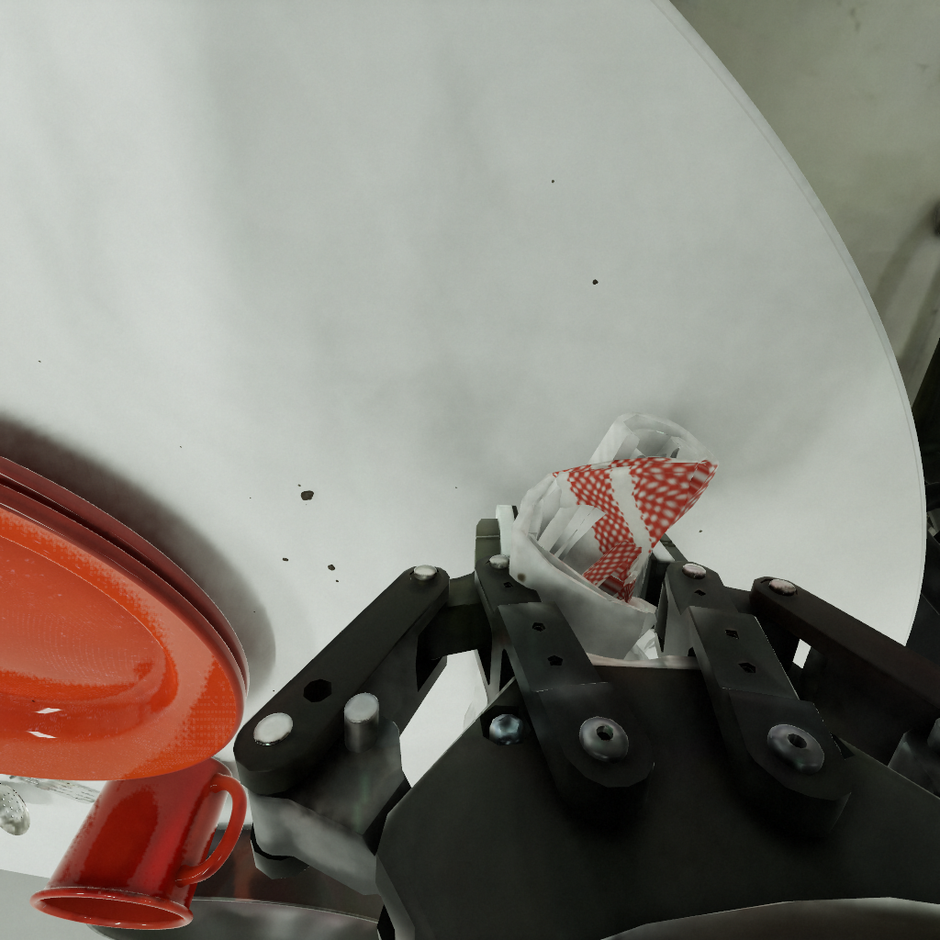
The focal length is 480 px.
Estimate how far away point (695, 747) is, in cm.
7.5
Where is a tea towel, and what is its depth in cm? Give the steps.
Position in the image: (657, 479)
Opposite edges: (522, 498), (655, 545)
Apparent size = √((655 - 522)² + (545 - 498)²) = 141 px
Actual size ≈ 3.2 cm
Depth = focal length · actual size / apparent size = 480 · 3.2 / 141 = 10.9 cm
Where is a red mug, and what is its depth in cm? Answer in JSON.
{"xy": [138, 880], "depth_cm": 28.1}
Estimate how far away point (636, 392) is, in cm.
16.0
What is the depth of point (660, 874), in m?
0.058
